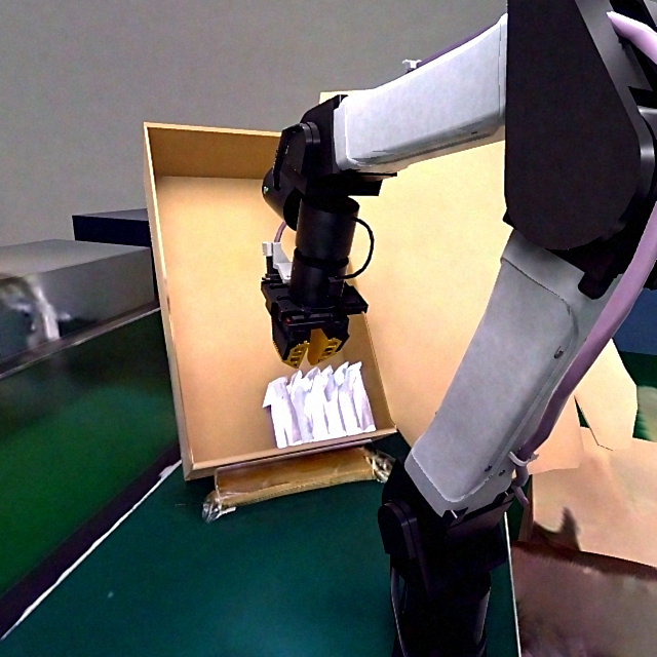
What's the distance from my viewpoint to pixel (343, 146)? About 0.374 m
distance camera pixel (216, 361) About 0.678 m
Estimate how far the white packet at (278, 401) lies from pixel (216, 361) in the physical scene. About 0.111 m
